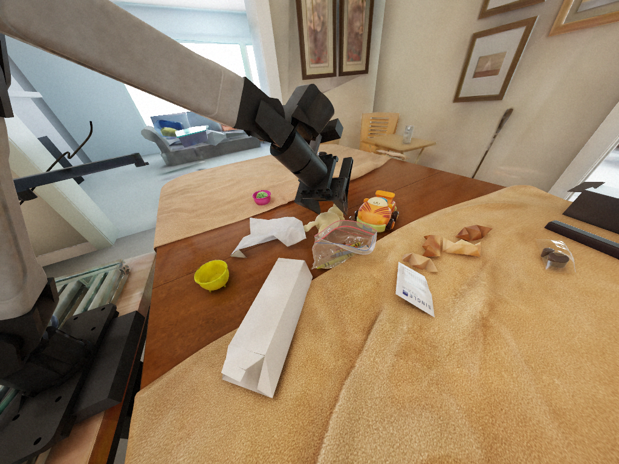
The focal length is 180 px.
The black bar at x=603, y=247 — depth? I need it in mm.
Answer:
Around 348 mm.
distance from the white crumpled paper at x=286, y=228 to the long white box at x=287, y=278? I need it in mm.
Answer:
Around 168 mm.
Give the depth of the clear plastic bag at x=340, y=230 relative to the camera. I need it in mm.
Answer:
Around 397 mm.
Can you estimate how far the black bar at x=603, y=247 is from the long black box at x=592, y=206? I need it in mm.
Answer:
Around 125 mm.
Estimate the distance that separates the clear plastic bag at x=340, y=230 and the yellow cup at x=210, y=278. I need it in mm.
Answer:
Around 290 mm.
Estimate the distance from the camera to the long black box at x=592, y=206. I need it in mm.
Answer:
Around 407 mm.
So how far away from us is the orange toy at x=385, y=208 in this picture? I need it in mm.
Answer:
Around 441 mm.
Please verify whether the lens is less than 880 mm from the white crumpled paper at x=286, y=228. Yes or no?
Answer:
Yes.
